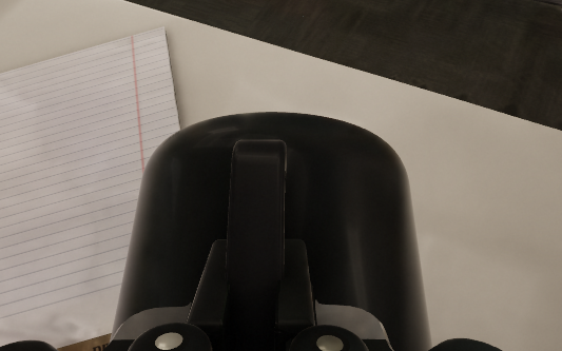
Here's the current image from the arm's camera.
> Of point (253, 166) and point (120, 348), which lies nearer to the camera?
point (120, 348)
> Tell me which of point (559, 245) and point (153, 142) sits nearer to the lens.
point (559, 245)
> what's the real distance point (216, 82) to point (253, 166)
Report lengths in centimetres. Number only.
27.1
> Depth of point (35, 189) from the viewer (centimetres)? Number only.
29.7
> how much further back is point (216, 82) compared to point (488, 304)
Report lengths in centimetres. Number only.
10.7
> How far is point (35, 189) from point (153, 142) (centimetres)? Number only.
10.1
